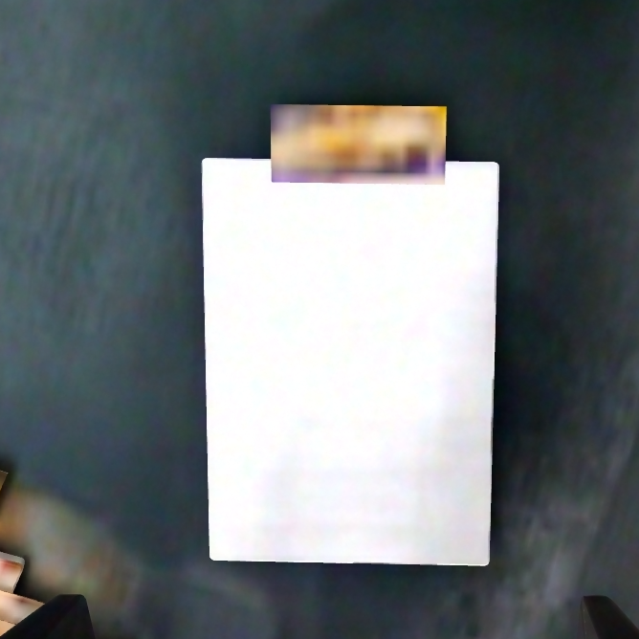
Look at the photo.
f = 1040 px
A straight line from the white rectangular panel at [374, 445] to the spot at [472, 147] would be 1.7 inches long.
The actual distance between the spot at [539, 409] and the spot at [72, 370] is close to 2.7 inches.
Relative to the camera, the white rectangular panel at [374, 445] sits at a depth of 5.9 inches.
